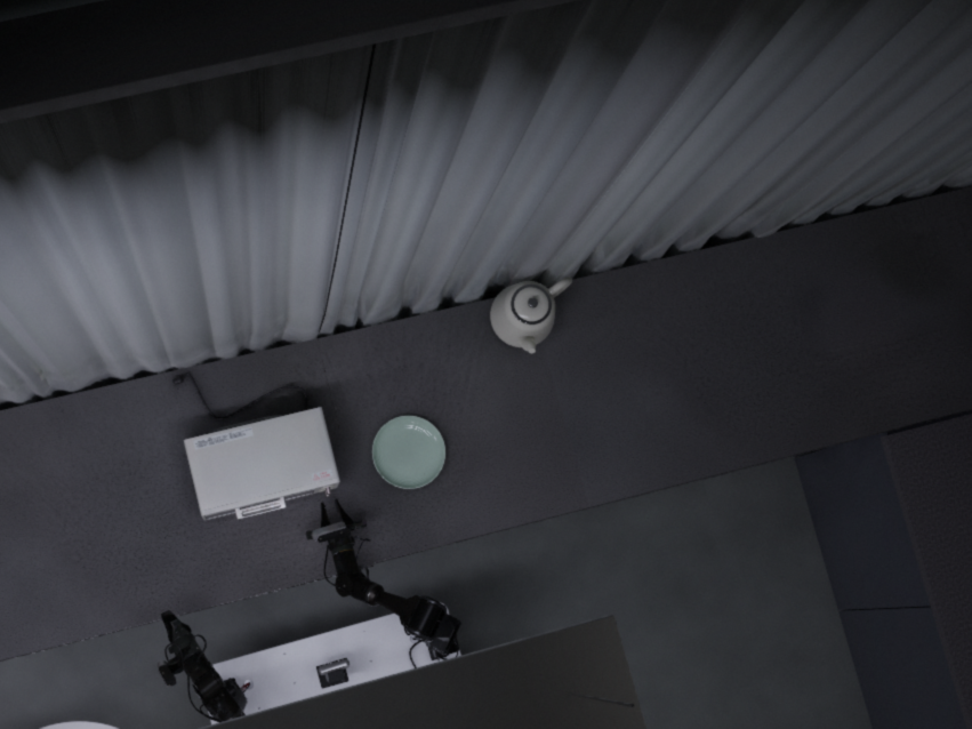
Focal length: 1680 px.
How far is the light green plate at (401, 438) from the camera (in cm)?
444.2
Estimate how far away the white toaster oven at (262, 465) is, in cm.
421.8
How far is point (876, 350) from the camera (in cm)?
459.4
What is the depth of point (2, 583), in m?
4.33
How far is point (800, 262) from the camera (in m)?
4.62
